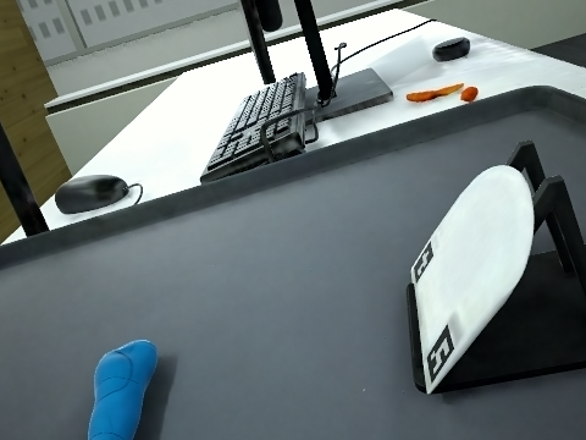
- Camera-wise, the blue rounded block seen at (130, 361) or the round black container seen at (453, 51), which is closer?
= blue rounded block
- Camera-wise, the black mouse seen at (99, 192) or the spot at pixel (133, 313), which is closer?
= spot at pixel (133, 313)
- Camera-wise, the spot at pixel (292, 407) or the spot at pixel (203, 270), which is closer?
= spot at pixel (292, 407)
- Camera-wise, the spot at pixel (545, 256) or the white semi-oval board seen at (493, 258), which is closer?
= white semi-oval board seen at (493, 258)
